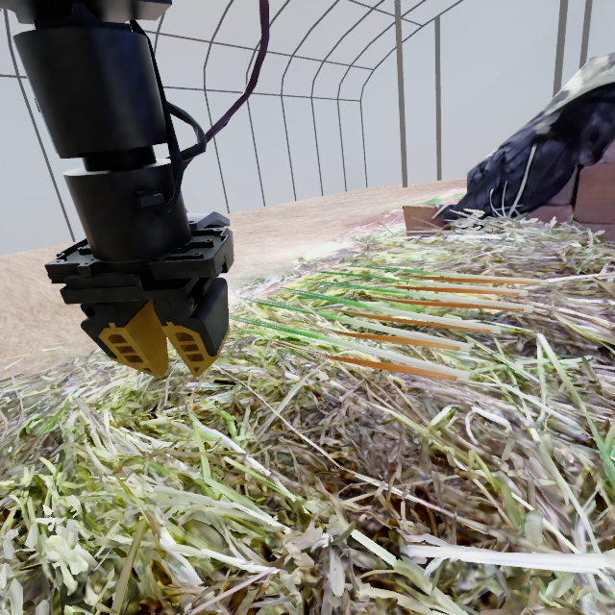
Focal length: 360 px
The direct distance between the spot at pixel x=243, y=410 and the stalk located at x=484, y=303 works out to 37.7 cm.
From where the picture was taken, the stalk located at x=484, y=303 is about 53.7 cm away.
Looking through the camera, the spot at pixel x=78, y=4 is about 15.6 cm away.
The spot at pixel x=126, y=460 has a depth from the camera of 38.2 cm.
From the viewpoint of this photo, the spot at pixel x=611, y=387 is 48.0 cm away.
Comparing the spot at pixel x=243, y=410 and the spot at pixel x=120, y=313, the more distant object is the spot at pixel x=243, y=410.
